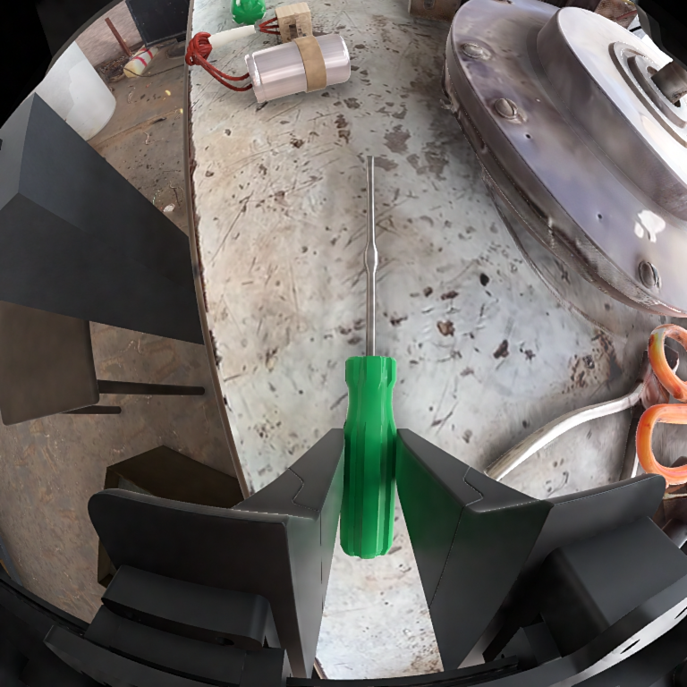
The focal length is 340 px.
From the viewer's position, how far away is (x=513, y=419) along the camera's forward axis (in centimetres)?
13.0

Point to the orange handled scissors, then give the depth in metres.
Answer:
(676,414), 0.106 metres

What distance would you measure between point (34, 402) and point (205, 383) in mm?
539

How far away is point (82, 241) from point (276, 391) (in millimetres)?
270

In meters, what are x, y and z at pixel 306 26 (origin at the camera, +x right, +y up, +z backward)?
(-0.022, 0.184, -0.132)

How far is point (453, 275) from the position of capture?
13.5 cm

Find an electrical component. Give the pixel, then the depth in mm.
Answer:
(309, 66), 119 mm

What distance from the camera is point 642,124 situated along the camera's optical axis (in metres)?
0.07

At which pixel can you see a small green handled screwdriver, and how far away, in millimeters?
[378, 374], 99 millimeters

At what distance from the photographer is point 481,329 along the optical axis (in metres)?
0.13

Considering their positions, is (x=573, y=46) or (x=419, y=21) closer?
(x=573, y=46)

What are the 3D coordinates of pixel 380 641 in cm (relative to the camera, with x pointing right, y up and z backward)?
(1.9, -15.0, -12.0)

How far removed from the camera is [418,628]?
121 mm

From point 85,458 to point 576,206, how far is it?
1.41 m

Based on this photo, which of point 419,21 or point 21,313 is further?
point 21,313

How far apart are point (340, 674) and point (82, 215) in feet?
1.31

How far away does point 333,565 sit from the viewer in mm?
124

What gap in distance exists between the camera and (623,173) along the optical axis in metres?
0.08

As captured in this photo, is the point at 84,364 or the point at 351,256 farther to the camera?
the point at 84,364

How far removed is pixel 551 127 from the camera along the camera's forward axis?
0.273ft
